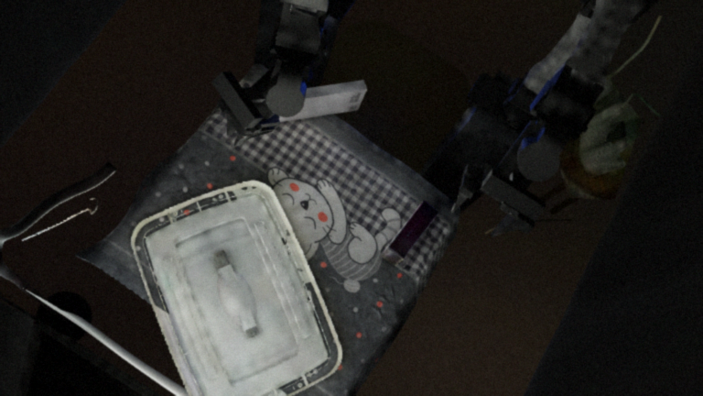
nearer the camera? the point at (291,27) or the white storage box lid at pixel (234,286)
Use a full sentence.
Answer: Between the point at (291,27) and the white storage box lid at pixel (234,286), the one closer to the camera is the point at (291,27).
Guess how far the small dark box at pixel (426,218) is from the lens. Report lengths in centimeters. Use a full sentence.
Answer: Along the camera's viewing axis, the small dark box at pixel (426,218) is 140 cm out.
I need to know if the point at (454,140) is closer than 300 cm to the camera.
Answer: yes
Find the distance between the point at (352,331) and the camera. Report lengths in centimeters. Use a full sentence.
Answer: In this image, the depth of the point at (352,331) is roughly 138 cm.
What's the camera's distance to the point at (12,309)? Report lengths in centimeters. Use a full sentence.
Answer: The point at (12,309) lies at roughly 83 cm from the camera.
I want to know how far the point at (484,154) is from the camera. Report lengths in centimeters. Use a full sentence.
Answer: From the viewpoint of this photo, the point at (484,154) is 164 cm away.
From where this photo was taken, how far away is the point at (261,385)? Report lengths in centimeters. Use a full sentence.
Answer: The point at (261,385) is at a depth of 132 cm.
Say the depth of the point at (239,91). Report lengths in centimeters. Use a full sentence.
Answer: Measured from the camera, the point at (239,91) is 116 cm away.
